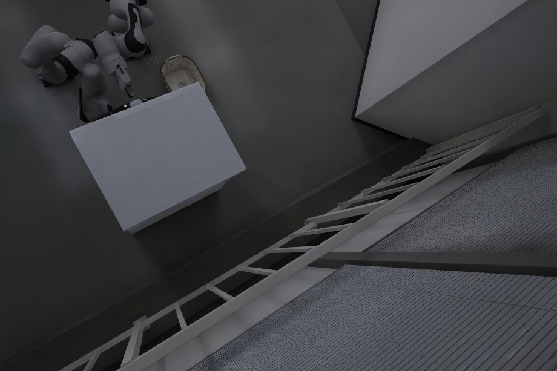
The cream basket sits 2.72 metres from the camera.
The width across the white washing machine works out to 0.60 metres.
